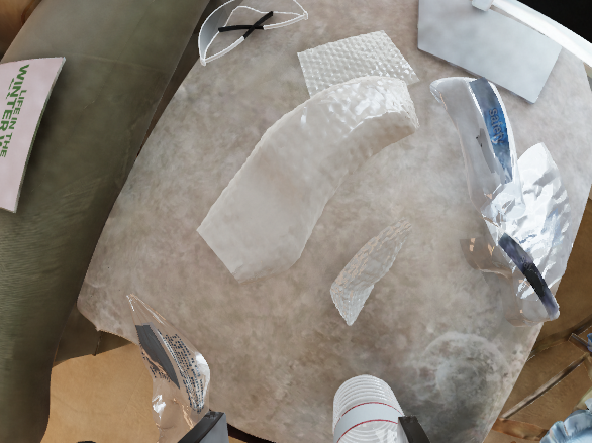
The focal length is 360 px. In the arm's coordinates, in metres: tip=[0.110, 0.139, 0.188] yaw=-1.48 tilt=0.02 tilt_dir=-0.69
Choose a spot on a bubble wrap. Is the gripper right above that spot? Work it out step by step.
Bubble wrap: at (359, 271)
Spot straight below the gripper: (329, 335)
Offset right in the image ~ 0.030 m
Offset up in the image ~ 0.068 m
Image right, in the arm's axes = (cos(yaw), sin(yaw)) = (cos(-1.48), sin(-1.48)) = (0.091, -0.996)
Image up, in the arm's axes = (-sin(yaw), cos(yaw)) = (0.996, 0.091)
Move = offset right * image right + offset up * image up = 0.030 * (0.091, -0.996) + 0.068 * (0.996, 0.091) = (0.070, -0.024) m
Target = tip + move = (0.110, 0.139) + (0.070, -0.024) = (0.180, 0.115) m
Length of the move = sqrt(0.070**2 + (-0.024)**2) = 0.074 m
Lined up (within 0.02 m)? 0.074 >= 0.02, so no
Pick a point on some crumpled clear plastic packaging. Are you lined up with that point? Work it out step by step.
Crumpled clear plastic packaging: at (166, 350)
Spot straight below the gripper: (329, 335)
Offset right in the image ~ -0.183 m
Offset up in the image ~ -0.023 m
Image right, in the arm's axes = (cos(yaw), sin(yaw)) = (cos(-1.48), sin(-1.48)) = (0.091, -0.996)
Image up, in the arm's axes = (-sin(yaw), cos(yaw)) = (0.996, 0.091)
Move = offset right * image right + offset up * image up = -0.183 * (0.091, -0.996) + (-0.023) * (0.996, 0.091) = (-0.040, 0.180) m
Target = tip + move = (0.110, 0.139) + (-0.040, 0.180) = (0.070, 0.319) m
Length of the move = sqrt((-0.040)**2 + 0.180**2) = 0.184 m
Lined up (within 0.02 m)? 0.184 >= 0.02, so no
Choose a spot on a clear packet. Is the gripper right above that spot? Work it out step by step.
Clear packet: at (537, 306)
Spot straight below the gripper: (329, 335)
Offset right in the image ~ 0.215 m
Offset up in the image ~ 0.030 m
Image right, in the arm's axes = (cos(yaw), sin(yaw)) = (cos(-1.48), sin(-1.48)) = (0.091, -0.996)
Image up, in the arm's axes = (-sin(yaw), cos(yaw)) = (0.996, 0.091)
Move = offset right * image right + offset up * image up = 0.215 * (0.091, -0.996) + 0.030 * (0.996, 0.091) = (0.049, -0.211) m
Target = tip + move = (0.110, 0.139) + (0.049, -0.211) = (0.159, -0.072) m
Length of the move = sqrt(0.049**2 + (-0.211)**2) = 0.217 m
Lined up (within 0.02 m)? 0.217 >= 0.02, so no
